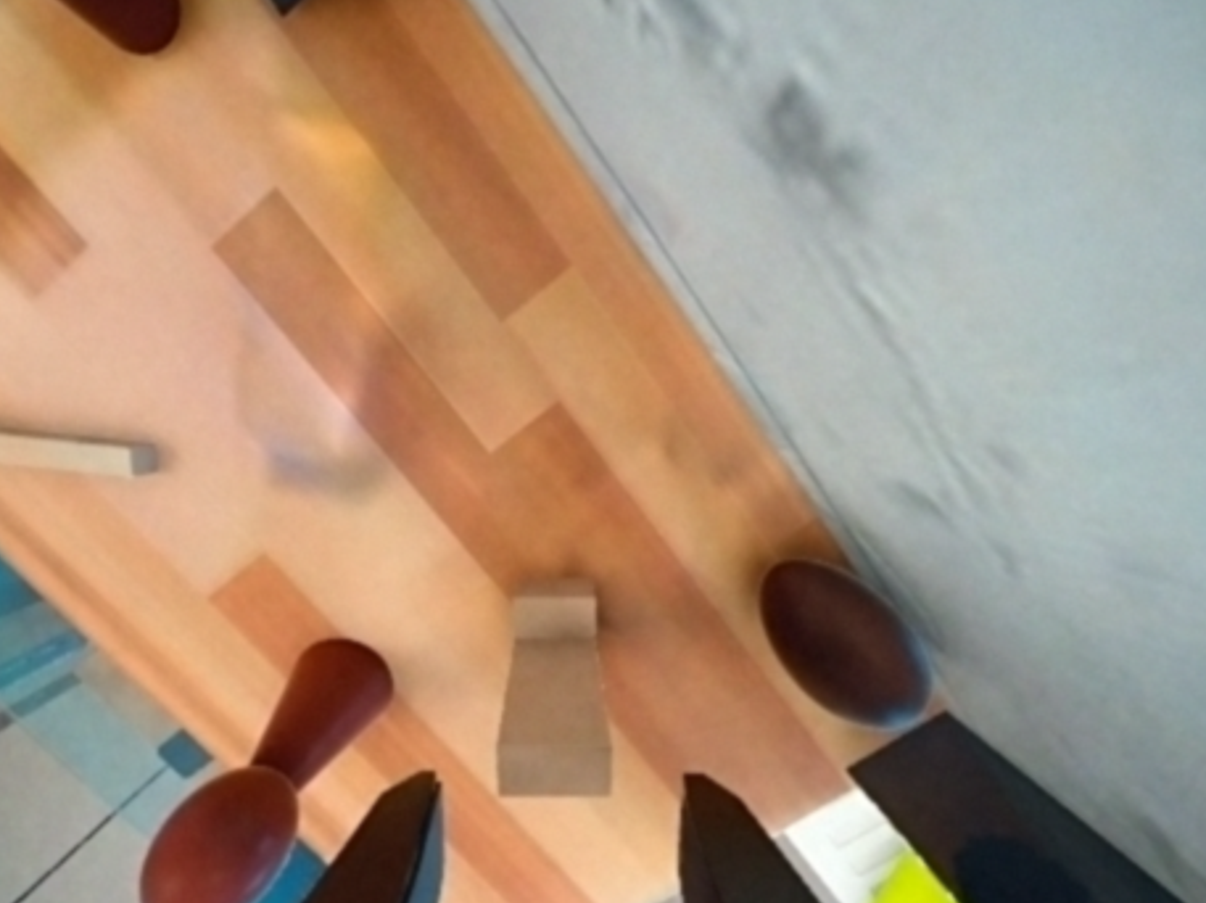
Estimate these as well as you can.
gripper opening for the wooden block ... 2.7 cm
breadth of the dark red egg ... 3.7 cm
measured depth of the dark red toy ... 9.2 cm
true distance the wooden block at (560, 682) to the dark red toy at (233, 830) ... 8.2 cm
